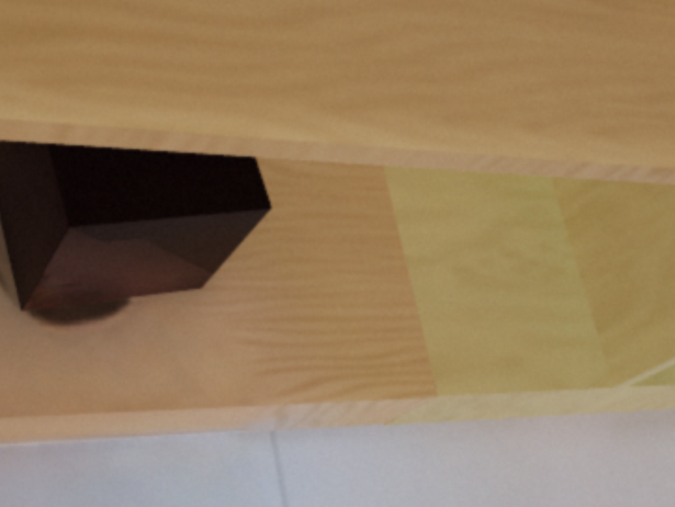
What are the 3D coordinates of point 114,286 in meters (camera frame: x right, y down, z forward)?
(-0.152, 0.022, 0.747)

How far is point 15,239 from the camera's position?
28.71 inches

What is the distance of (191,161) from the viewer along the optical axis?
2.279 feet

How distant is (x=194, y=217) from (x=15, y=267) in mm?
144

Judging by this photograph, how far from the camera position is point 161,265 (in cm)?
73.9

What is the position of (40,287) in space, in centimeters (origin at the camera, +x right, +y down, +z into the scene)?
(-19.3, 2.2, 70.7)

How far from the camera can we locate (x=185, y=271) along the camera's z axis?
2.506ft

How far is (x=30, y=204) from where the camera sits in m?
0.69

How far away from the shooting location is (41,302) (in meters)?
0.73

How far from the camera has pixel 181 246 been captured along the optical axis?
28.34 inches

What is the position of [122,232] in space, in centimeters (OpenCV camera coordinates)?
(-13.1, -1.3, 66.6)

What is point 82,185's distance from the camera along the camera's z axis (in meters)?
0.65

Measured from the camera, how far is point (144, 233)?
680 mm
